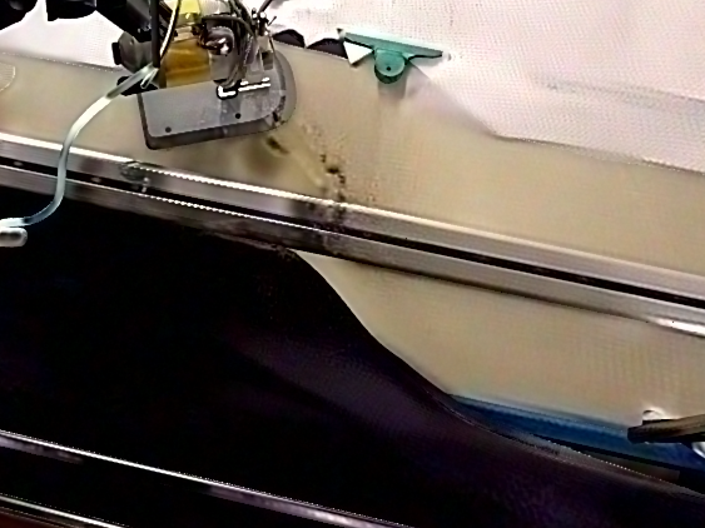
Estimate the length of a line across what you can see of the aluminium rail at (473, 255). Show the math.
Physical size ≈ 7.9 cm
Endpoints: (468, 285), (479, 230)
Apparent size = √((479 − 468)² + (285 − 230)²) = 56 px
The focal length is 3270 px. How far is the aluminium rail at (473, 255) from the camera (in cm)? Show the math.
Depth = focal length × physical size ÷ apparent size = 3270 × 7.9 ÷ 56 = 461.3 cm
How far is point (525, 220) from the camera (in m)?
4.512
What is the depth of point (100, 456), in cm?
403.5
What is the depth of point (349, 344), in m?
4.460
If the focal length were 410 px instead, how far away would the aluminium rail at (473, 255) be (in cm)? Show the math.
Depth = focal length × physical size ÷ apparent size = 410 × 7.9 ÷ 56 = 57.8 cm
